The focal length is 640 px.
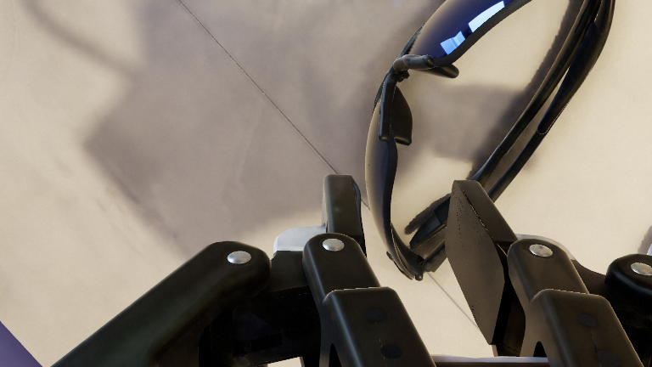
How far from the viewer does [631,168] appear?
0.735 ft

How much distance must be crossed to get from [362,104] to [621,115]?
0.092 metres

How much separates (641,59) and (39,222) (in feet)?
0.932

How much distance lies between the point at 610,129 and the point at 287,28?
0.124 meters

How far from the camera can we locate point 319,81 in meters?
0.253

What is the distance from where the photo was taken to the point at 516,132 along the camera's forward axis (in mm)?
223

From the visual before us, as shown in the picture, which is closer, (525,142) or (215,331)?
(215,331)

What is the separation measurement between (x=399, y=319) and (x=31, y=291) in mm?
309

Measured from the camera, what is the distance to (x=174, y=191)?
29.5 cm

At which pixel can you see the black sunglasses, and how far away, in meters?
[384, 133], 0.213 meters

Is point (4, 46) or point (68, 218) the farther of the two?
point (68, 218)

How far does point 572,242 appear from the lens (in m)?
0.240

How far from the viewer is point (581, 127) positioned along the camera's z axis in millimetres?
225

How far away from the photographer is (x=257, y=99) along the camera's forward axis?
265 millimetres

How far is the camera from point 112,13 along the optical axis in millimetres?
275

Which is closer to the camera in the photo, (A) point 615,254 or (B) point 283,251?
(B) point 283,251

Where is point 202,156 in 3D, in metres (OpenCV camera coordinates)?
(-0.054, -0.012, 0.283)

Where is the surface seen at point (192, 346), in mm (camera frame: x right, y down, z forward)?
(-21, 26, 101)
